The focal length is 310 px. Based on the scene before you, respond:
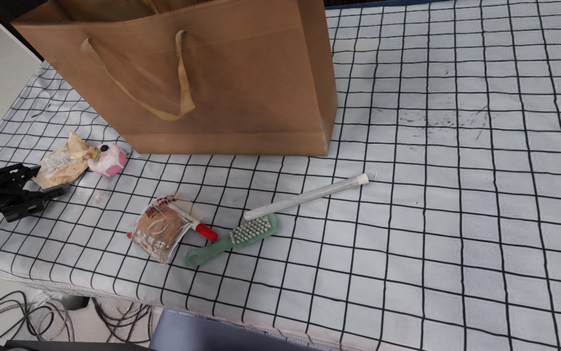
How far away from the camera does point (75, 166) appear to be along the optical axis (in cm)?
63.5

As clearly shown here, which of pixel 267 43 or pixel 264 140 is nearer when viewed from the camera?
pixel 267 43

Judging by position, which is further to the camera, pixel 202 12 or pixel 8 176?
pixel 8 176

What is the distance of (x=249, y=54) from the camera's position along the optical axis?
0.382m

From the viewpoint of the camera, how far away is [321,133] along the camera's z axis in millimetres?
500

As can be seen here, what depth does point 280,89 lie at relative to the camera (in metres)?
0.429

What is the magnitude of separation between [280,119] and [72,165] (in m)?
0.453

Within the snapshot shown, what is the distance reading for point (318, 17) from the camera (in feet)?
1.417

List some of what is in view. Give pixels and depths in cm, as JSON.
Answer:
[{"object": "pink cake", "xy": [111, 159], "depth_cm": 61.2}, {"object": "clear tube", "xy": [322, 192], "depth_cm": 49.9}, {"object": "green utensil", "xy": [255, 235], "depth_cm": 49.4}, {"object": "bread", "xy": [182, 213], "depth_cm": 50.9}]

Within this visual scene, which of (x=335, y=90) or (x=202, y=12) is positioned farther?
(x=335, y=90)

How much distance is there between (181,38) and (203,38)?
2.8cm

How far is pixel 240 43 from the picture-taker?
37.0 cm

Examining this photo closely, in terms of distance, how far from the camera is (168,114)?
45.4 cm

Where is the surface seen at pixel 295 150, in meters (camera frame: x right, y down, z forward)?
(0.026, -0.044, 0.550)

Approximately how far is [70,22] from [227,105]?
213 mm

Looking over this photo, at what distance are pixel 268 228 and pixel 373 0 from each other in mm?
846

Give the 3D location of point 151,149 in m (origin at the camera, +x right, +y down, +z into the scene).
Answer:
(-0.261, -0.053, 0.628)

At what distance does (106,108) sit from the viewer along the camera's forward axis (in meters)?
0.536
